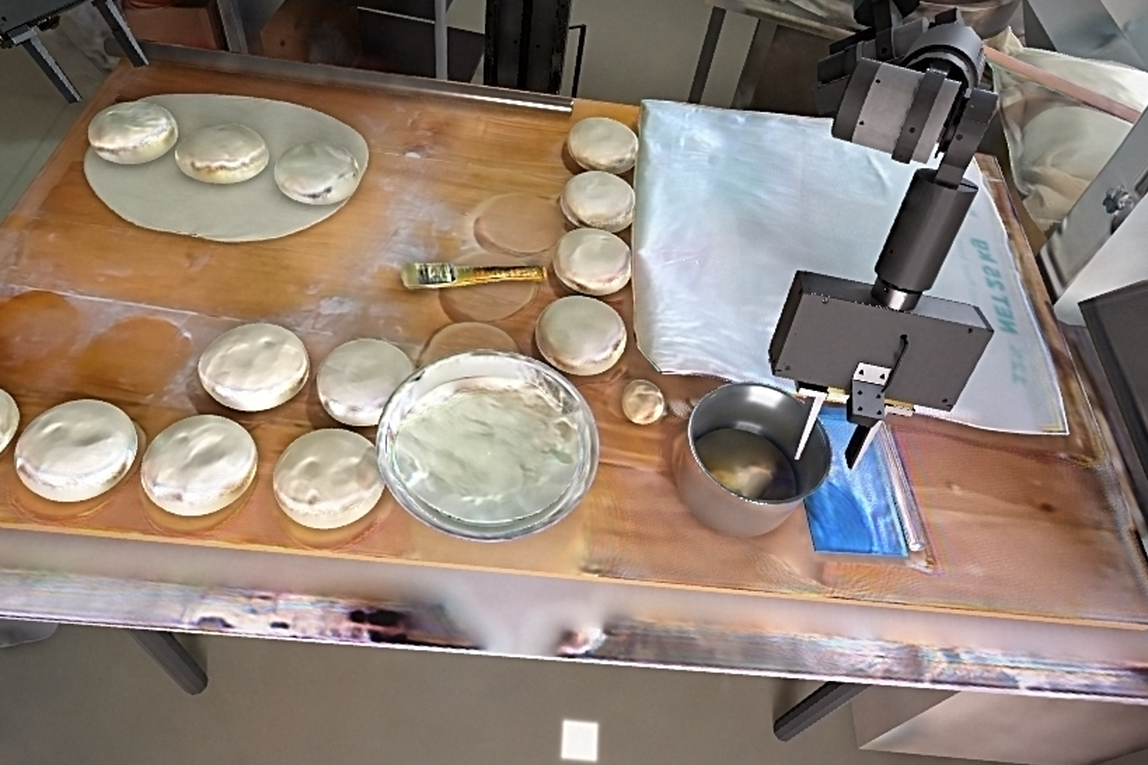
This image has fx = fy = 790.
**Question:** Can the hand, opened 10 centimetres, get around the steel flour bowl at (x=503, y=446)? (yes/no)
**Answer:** No.

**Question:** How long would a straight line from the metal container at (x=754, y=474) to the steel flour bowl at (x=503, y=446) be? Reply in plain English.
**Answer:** Roughly 25.3 centimetres.

